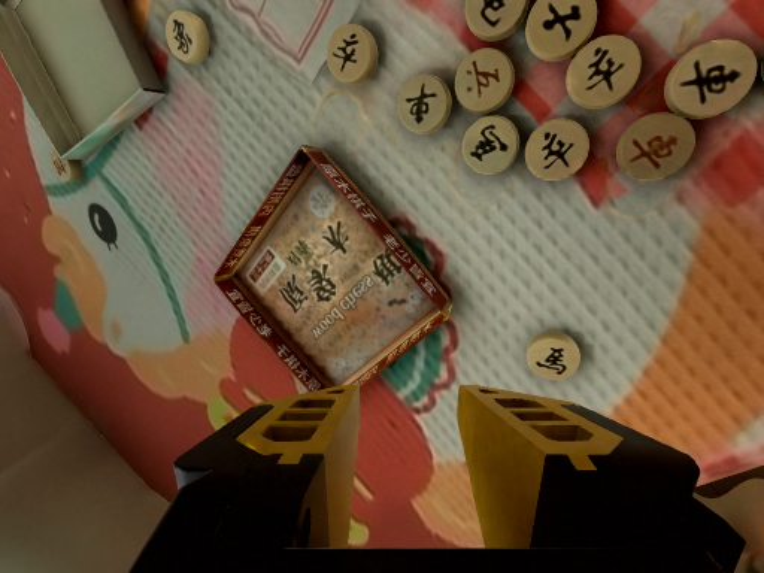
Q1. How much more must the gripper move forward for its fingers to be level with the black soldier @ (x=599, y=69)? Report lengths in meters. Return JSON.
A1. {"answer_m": 0.060}

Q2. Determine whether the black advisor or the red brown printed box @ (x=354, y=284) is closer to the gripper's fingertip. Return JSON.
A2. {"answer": "red brown printed box"}

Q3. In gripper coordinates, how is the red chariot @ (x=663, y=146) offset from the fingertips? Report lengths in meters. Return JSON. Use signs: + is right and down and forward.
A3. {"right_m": 0.105, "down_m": -0.085, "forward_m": 0.051}

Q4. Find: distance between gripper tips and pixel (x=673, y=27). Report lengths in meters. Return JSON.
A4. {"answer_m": 0.176}

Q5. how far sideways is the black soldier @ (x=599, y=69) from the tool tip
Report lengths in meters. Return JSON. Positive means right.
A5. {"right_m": 0.078}

